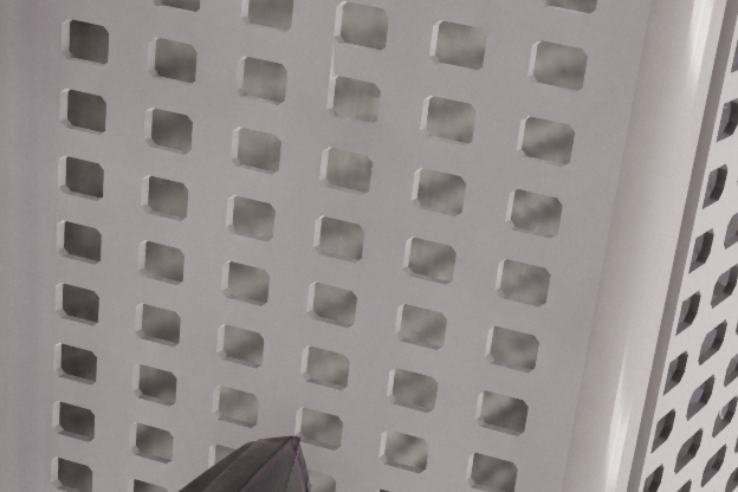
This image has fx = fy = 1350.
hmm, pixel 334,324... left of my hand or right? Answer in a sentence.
From the hand's current position, pixel 334,324 is to the left.
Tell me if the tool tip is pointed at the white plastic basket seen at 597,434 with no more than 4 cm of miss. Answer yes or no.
No
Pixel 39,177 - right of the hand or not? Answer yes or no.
No
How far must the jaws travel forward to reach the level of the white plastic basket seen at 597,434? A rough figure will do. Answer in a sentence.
The axial distance from the jaws to the white plastic basket seen at 597,434 is 3 cm.
